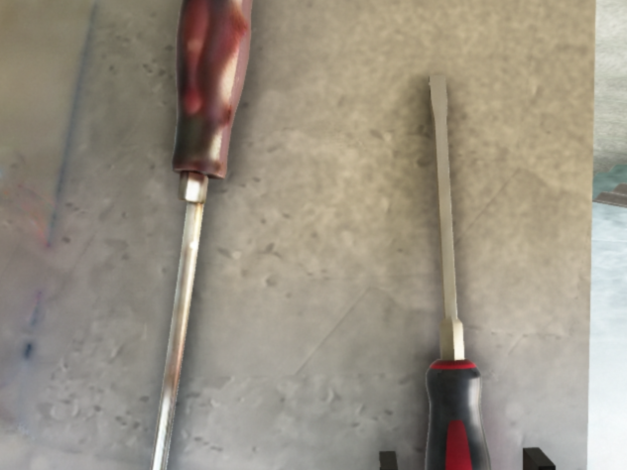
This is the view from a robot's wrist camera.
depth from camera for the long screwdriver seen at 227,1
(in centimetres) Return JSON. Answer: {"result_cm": 21}
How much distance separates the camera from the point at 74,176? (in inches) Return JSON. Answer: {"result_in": 9}
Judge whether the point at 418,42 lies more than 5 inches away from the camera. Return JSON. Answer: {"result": true}
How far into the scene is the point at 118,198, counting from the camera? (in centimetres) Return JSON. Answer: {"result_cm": 23}
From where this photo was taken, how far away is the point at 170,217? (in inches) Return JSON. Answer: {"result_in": 9}
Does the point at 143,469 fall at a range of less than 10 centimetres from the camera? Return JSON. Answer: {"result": false}
